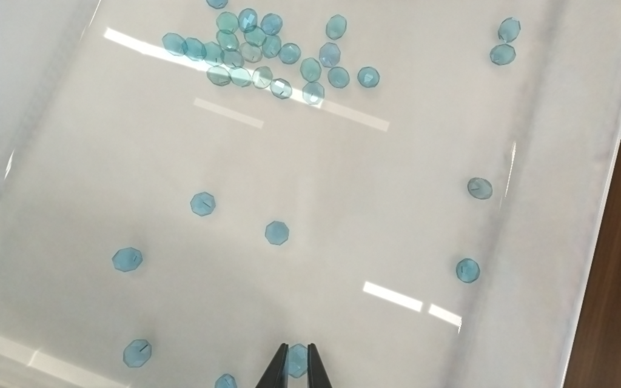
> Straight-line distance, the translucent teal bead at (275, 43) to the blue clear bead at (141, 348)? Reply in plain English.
The actual distance between the translucent teal bead at (275, 43) and the blue clear bead at (141, 348) is close to 148 millimeters.
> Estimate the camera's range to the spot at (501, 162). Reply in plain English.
Looking through the camera, the spot at (501, 162) is about 121 millimeters away.
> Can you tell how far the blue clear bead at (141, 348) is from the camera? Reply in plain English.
The scene depth at the blue clear bead at (141, 348) is 105 millimeters.
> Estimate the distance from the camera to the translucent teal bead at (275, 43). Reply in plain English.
As far as I can tell, the translucent teal bead at (275, 43) is 116 millimeters from the camera.
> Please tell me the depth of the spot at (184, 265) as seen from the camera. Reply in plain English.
The z-distance from the camera to the spot at (184, 265) is 115 millimeters.
